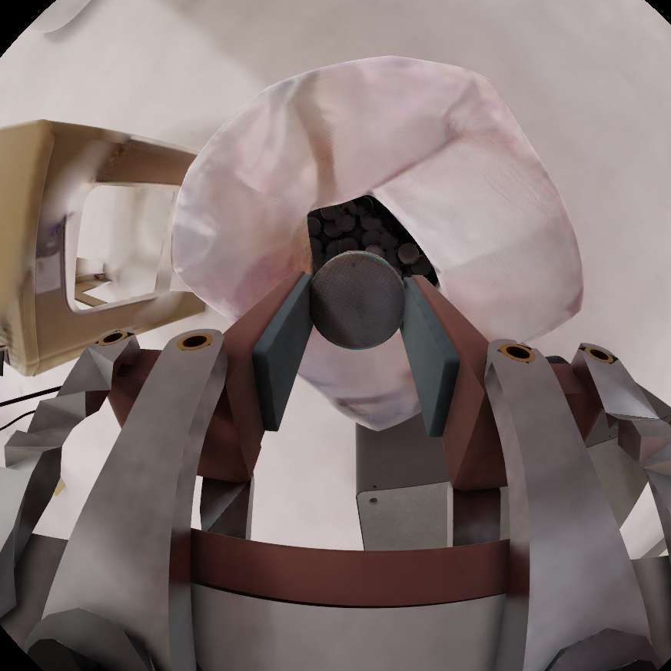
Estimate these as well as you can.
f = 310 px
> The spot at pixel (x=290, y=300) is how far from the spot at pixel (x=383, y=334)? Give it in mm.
38 millimeters
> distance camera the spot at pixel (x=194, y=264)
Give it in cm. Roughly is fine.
24 centimeters
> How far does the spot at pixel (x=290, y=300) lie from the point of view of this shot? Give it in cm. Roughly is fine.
8 centimeters
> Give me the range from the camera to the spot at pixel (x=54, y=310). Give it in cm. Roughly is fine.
26 centimeters
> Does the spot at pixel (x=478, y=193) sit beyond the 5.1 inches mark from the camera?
yep
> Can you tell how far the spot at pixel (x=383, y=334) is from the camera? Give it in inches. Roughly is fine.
4 inches
